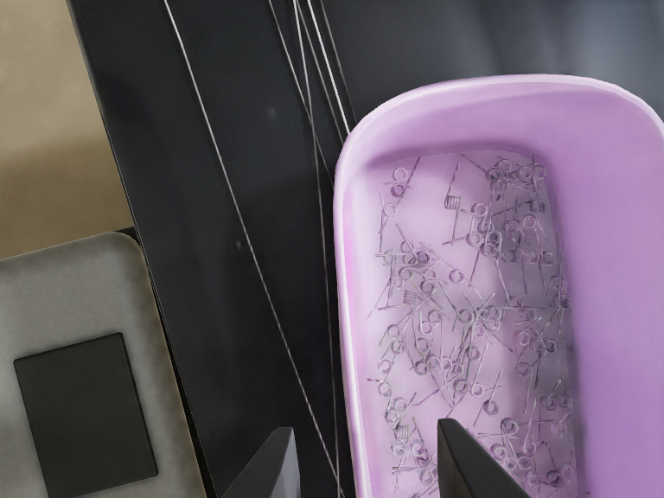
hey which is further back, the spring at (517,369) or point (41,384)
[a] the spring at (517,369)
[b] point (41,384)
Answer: [b] point (41,384)
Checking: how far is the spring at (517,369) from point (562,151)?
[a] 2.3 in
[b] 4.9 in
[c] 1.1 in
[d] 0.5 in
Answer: [a] 2.3 in
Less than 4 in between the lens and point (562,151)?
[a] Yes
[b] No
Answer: [b] No
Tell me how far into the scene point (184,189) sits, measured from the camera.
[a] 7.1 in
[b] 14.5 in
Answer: [a] 7.1 in
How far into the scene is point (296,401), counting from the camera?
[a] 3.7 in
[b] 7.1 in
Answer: [b] 7.1 in
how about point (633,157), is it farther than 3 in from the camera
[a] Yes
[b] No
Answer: [a] Yes
